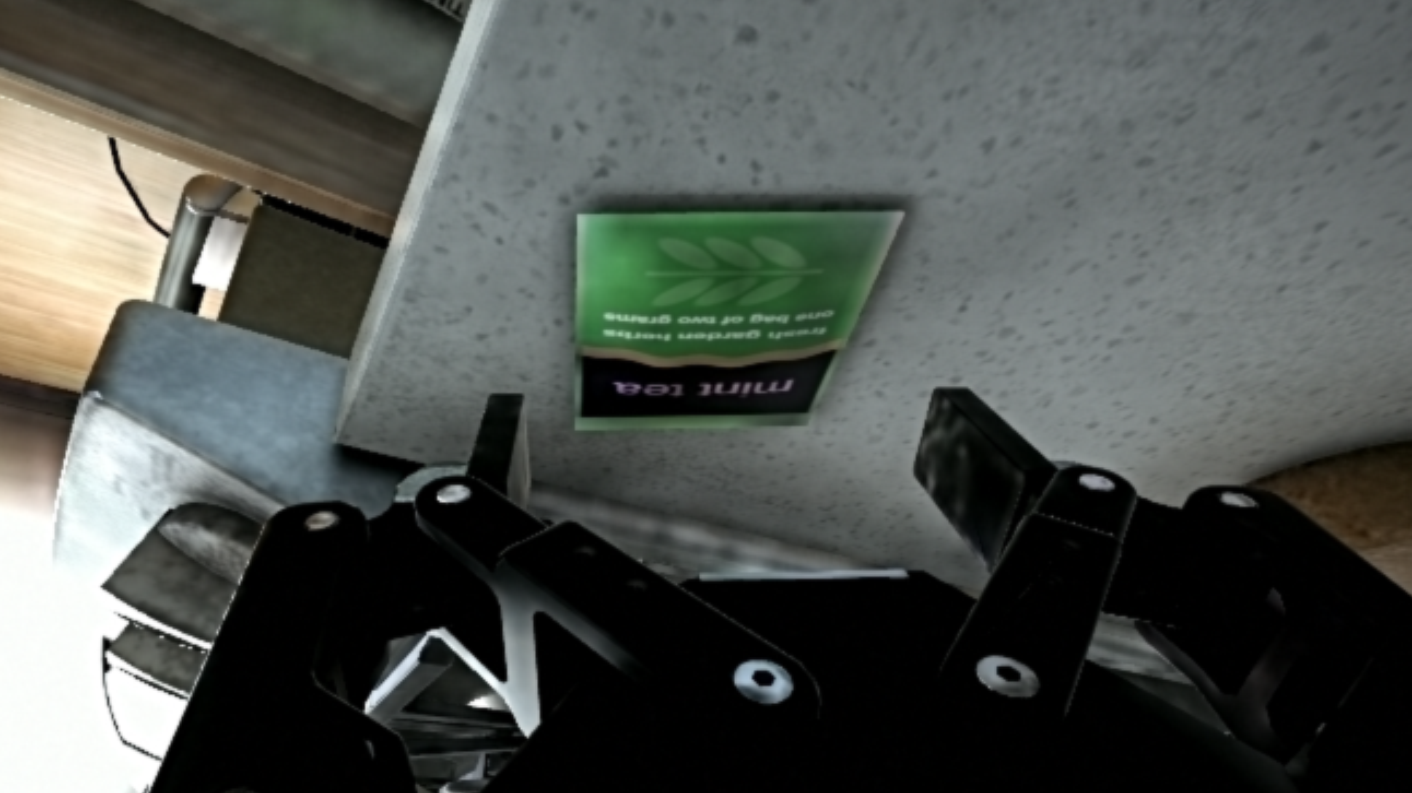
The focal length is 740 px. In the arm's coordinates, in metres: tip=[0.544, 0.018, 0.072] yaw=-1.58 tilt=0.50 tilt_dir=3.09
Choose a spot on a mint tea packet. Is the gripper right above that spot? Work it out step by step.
Mint tea packet: at (787, 296)
Spot straight below the gripper: (703, 342)
Gap right in the image ≈ 0.018 m
Gap up in the image ≈ 0.015 m
Image right, in the arm's axes = (cos(yaw), sin(yaw)) = (cos(-1.58), sin(-1.58)) = (-0.009, -1.000)
Image up, in the arm's axes = (-sin(yaw), cos(yaw)) = (1.000, -0.009)
Move = gap right · image right + gap up · image up = 0.018 · (-0.009, -1.000) + 0.015 · (1.000, -0.009) = (0.015, -0.018) m
Target = tip + move = (0.544, 0.018) + (0.015, -0.018) = (0.559, 0.000) m
Length of the move = √(0.015² + (-0.018)²) = 0.023 m
Lined up (within 0.02 m)? 0.023 ≥ 0.02, so no
